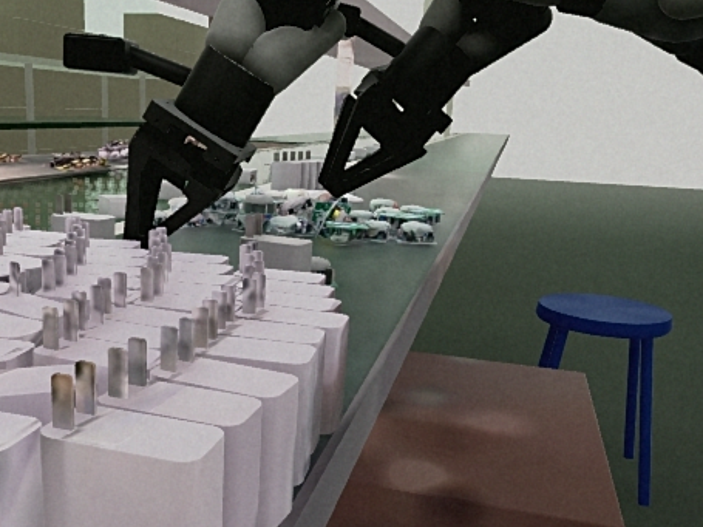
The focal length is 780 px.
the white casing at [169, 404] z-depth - 24 cm
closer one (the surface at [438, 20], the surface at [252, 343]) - The surface at [252, 343]
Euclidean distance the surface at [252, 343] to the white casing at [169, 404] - 7 cm
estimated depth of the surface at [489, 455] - 114 cm
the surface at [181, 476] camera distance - 20 cm
